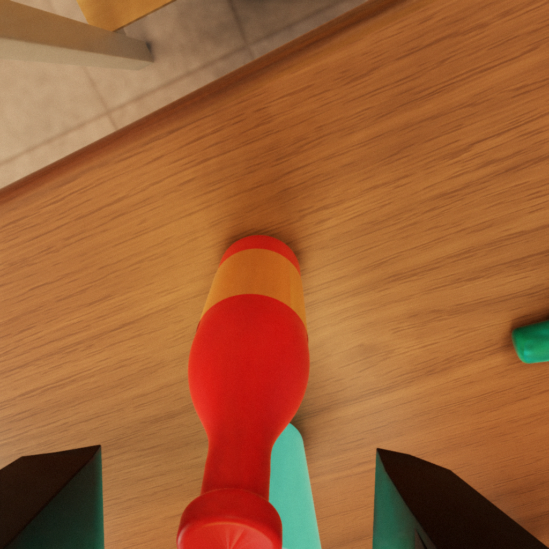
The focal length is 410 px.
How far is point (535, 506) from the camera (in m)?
0.220
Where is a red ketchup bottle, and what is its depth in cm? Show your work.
Location: (271, 372)
Endpoints: (189, 389), (303, 397)
Size in pixels = sqrt((303 - 189)^2 + (397 - 389)^2) = 114 px
Physical size ≈ 2.7 cm
Distance from the camera = focal length * physical size / size in pixels = 410 * 2.7 / 114 = 9.7 cm
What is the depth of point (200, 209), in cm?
15.2
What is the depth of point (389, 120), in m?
0.138
